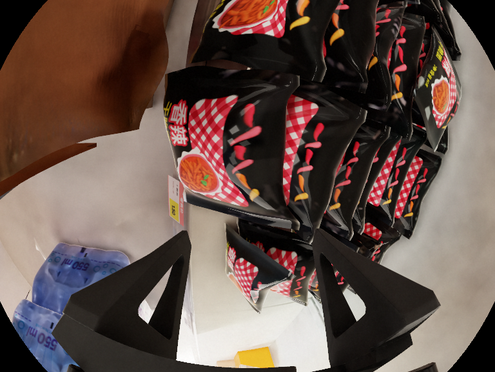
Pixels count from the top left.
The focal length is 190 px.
**Which way and how far, horizontally and vertically, to line the fingers up with the surface at column 437, row 104?
(a) 197 mm to the left and 100 mm up (b) 197 mm to the right and 100 mm down (c) 197 mm to the right and 100 mm up (d) 197 mm to the left and 100 mm down**
(c) 197 mm to the right and 100 mm up

**am I lined up on the surface at column 198, row 82 to within 50 mm
(a) Yes (b) No**
(b) No

**How far to go forward till I'm level with the surface at column 135, row 44?**
17 mm

**In the wrist camera image, what side-to-side and up-down translation aligns the tool tip with the surface at column 135, row 44?
(a) 62 mm to the left and 112 mm down (b) 62 mm to the right and 112 mm up (c) 62 mm to the left and 112 mm up (d) 62 mm to the right and 112 mm down**
(c) 62 mm to the left and 112 mm up

**Quick one: depth of the surface at column 198, row 82?
(a) 66 mm (b) 152 mm (c) 231 mm (d) 100 mm**
(b) 152 mm

